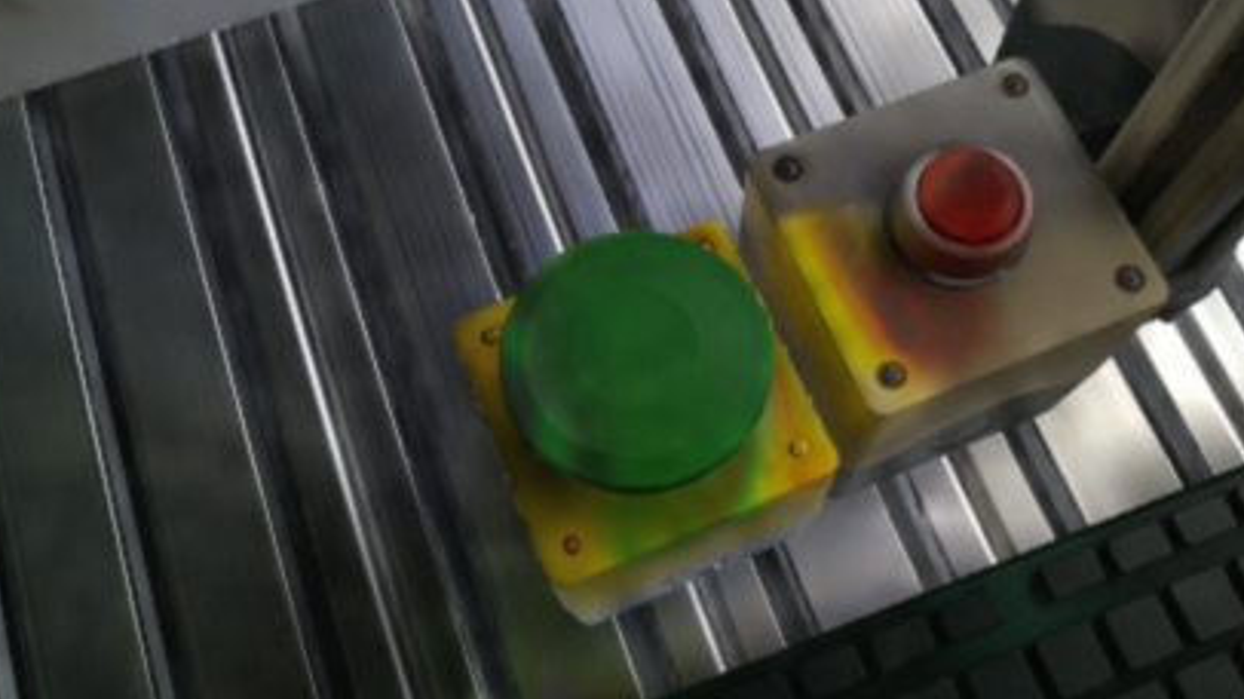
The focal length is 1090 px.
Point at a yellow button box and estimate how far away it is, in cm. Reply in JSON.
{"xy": [684, 412], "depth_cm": 21.0}
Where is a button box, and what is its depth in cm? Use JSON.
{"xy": [945, 268], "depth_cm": 23.1}
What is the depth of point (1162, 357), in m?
0.319
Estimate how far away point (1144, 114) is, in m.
0.245
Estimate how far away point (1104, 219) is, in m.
0.242
